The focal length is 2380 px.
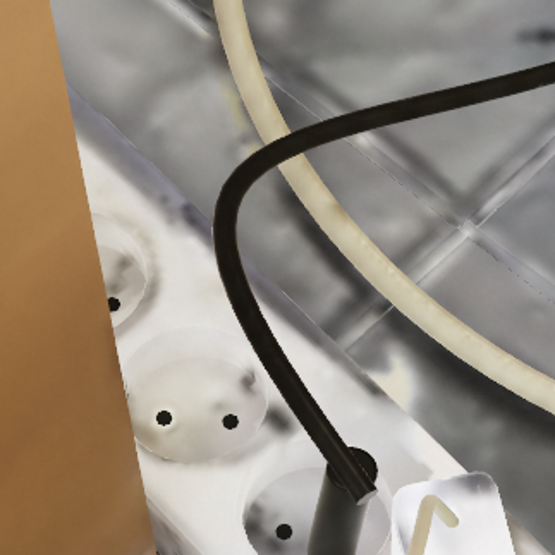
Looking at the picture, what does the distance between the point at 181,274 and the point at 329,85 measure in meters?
0.096

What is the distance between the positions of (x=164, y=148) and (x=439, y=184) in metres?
0.077

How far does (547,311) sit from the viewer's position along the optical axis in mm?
639

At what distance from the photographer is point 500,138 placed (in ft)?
2.188

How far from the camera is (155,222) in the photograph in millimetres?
616

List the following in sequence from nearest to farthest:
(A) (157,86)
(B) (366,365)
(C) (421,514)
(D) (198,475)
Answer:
1. (C) (421,514)
2. (D) (198,475)
3. (B) (366,365)
4. (A) (157,86)

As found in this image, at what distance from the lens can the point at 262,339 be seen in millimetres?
554

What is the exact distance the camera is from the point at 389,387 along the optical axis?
0.629m

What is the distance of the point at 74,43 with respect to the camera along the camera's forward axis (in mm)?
687

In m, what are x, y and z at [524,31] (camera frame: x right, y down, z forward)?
(0.071, -0.070, 0.684)

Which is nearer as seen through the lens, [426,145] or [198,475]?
[198,475]

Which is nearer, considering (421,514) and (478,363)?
(421,514)

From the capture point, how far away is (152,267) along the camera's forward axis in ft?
2.000

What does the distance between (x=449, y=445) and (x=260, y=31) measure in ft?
0.464

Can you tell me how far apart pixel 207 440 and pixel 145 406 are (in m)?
0.019

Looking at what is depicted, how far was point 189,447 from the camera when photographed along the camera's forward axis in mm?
601

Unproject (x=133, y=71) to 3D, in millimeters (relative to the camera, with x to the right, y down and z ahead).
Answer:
(-41, -58, 681)

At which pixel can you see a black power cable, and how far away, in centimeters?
(337, 552), 56.1 centimeters
